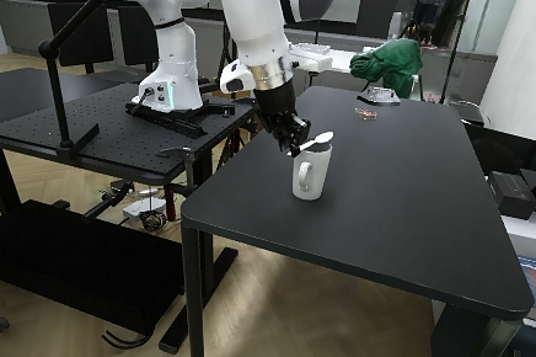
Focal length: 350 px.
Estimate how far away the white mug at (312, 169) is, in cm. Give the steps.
True size ≈ 7.4 cm
Endpoints: (293, 165), (325, 173)
Size in the image = √((325 − 293)² + (173 − 165)²) = 33 px
Distance = focal length × true size / size in the image = 350 × 7.4 / 33 = 78.5 cm
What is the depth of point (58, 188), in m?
2.185
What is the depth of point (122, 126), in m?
1.076
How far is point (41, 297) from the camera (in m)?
1.454
